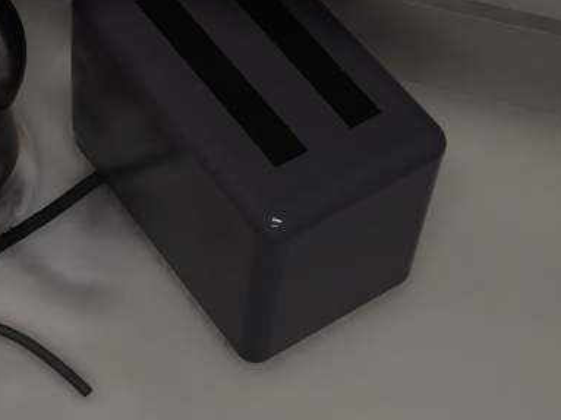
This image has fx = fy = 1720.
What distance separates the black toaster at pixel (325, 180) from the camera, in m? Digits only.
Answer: 1.19
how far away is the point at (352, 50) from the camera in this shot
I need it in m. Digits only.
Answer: 1.26
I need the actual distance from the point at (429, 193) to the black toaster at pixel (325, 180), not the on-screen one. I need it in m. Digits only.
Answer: 0.11
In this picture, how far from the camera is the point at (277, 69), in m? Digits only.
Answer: 1.24
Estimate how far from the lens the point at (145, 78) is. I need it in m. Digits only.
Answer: 1.23
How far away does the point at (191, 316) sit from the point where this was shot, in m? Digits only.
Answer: 1.34
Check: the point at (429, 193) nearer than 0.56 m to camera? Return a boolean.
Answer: False
